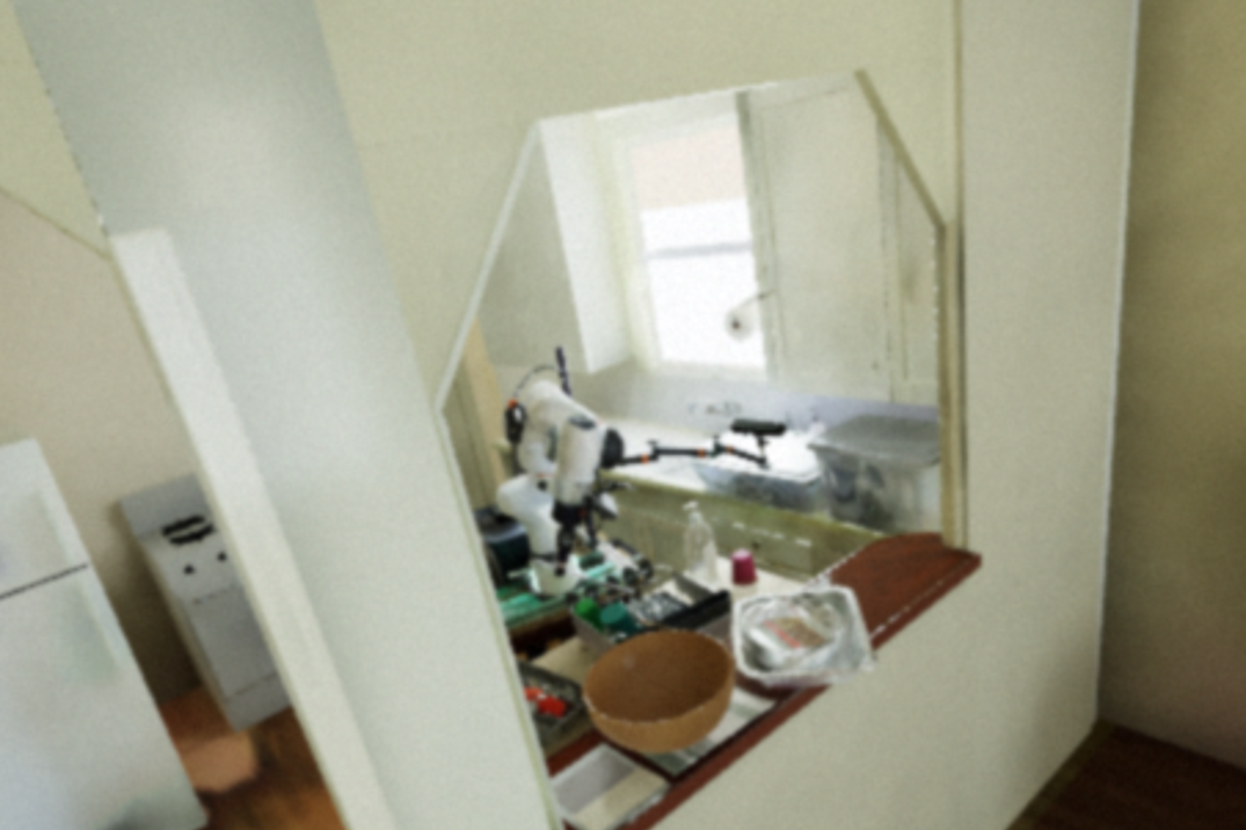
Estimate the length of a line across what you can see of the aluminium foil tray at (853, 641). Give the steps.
Physical size ≈ 26.3 cm
Edges: (733, 646), (865, 631)
Apparent size = √((865 − 733)² + (646 − 631)²) = 133 px
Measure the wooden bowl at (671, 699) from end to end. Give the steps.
Physical size ≈ 28.8 cm
Edges: (581, 690), (733, 690)
Apparent size = 733 − 581 = 152 px
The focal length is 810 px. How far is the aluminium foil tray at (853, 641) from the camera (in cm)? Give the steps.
Distance from the camera = focal length × physical size ÷ apparent size = 810 × 26.3 ÷ 133 = 160.2 cm
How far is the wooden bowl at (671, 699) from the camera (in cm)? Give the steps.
Distance from the camera = focal length × physical size ÷ apparent size = 810 × 28.8 ÷ 152 = 153.5 cm
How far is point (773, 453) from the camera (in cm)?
284.0
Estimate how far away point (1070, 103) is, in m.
1.87
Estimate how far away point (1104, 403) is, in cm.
232.2
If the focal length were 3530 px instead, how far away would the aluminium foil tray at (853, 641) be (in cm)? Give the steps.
Distance from the camera = focal length × physical size ÷ apparent size = 3530 × 26.3 ÷ 133 = 698.0 cm
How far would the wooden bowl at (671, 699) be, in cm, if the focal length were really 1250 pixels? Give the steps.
Distance from the camera = focal length × physical size ÷ apparent size = 1250 × 28.8 ÷ 152 = 236.8 cm
